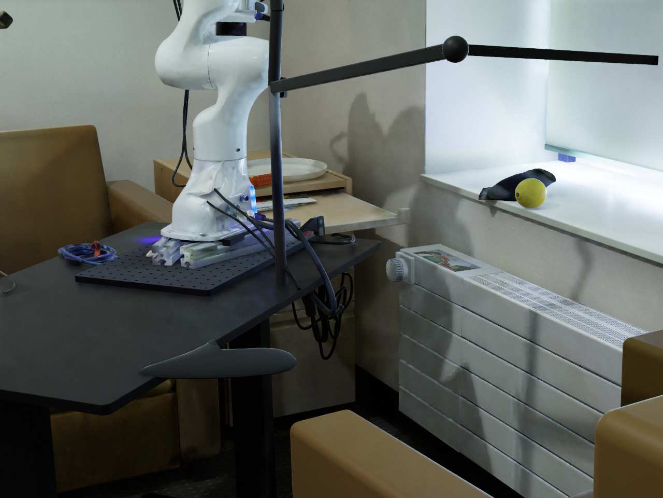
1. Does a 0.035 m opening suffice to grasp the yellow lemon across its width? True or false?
false
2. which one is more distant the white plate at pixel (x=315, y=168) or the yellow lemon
the white plate
